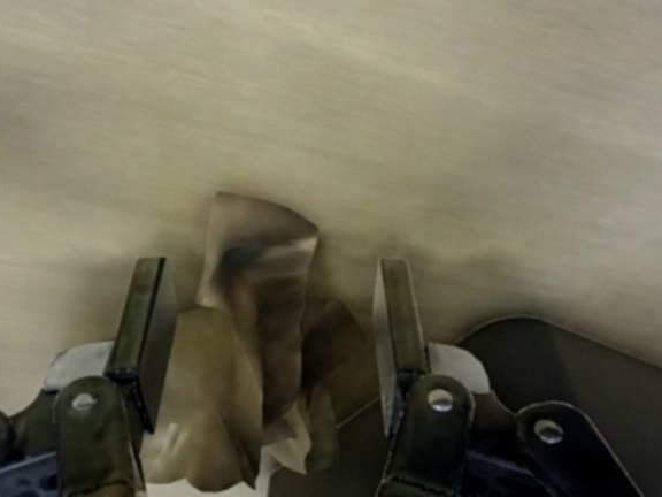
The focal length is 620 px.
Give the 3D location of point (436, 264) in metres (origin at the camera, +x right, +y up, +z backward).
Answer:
(0.028, -0.004, -0.169)

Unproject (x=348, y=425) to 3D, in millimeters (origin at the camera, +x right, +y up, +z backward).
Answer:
(7, -66, -230)

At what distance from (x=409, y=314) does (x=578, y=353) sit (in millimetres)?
78

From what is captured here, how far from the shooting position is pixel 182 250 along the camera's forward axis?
16.1 cm

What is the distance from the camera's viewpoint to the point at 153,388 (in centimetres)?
13.1

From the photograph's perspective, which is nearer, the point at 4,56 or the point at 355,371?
the point at 4,56

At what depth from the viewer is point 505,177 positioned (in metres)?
0.146

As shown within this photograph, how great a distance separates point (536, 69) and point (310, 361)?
0.107m

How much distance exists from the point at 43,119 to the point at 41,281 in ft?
0.191

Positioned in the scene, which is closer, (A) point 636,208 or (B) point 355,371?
(A) point 636,208

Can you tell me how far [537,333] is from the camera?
18.1 cm

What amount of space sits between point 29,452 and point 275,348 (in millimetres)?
63

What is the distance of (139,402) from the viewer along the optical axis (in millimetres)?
123

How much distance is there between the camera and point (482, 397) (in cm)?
12.0

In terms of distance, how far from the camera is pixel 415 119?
13.2 centimetres

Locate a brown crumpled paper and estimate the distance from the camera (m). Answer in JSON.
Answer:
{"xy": [251, 273], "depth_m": 0.145}

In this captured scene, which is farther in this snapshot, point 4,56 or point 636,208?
point 636,208

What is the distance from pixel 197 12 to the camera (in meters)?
0.112
